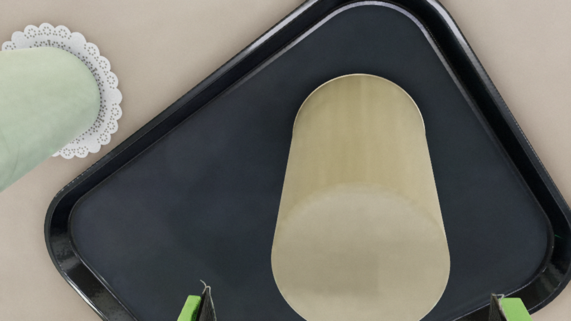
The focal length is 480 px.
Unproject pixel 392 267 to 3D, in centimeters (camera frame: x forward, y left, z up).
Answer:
(17.4, -3.9, -3.9)

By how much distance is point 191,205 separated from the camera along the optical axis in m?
0.361

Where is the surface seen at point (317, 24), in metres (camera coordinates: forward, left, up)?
(0.303, -0.020, 0.086)

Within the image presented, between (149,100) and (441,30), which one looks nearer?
(441,30)

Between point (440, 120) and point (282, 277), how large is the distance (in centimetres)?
18.1

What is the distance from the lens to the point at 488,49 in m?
0.297

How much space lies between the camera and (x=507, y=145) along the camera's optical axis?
0.309m

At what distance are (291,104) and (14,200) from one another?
0.796 ft

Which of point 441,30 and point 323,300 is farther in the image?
point 441,30

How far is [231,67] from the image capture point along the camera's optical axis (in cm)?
30.6

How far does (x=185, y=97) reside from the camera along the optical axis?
31.7cm

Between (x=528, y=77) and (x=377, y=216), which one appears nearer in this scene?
(x=377, y=216)

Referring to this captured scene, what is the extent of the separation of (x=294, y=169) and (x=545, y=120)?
0.190 meters

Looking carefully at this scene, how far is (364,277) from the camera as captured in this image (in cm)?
17.7

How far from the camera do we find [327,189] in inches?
6.69

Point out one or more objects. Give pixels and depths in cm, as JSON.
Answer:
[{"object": "beige cup", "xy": [373, 263], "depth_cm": 17.5}]

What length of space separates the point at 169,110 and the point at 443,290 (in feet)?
0.707

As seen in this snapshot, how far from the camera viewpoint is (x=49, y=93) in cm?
27.9
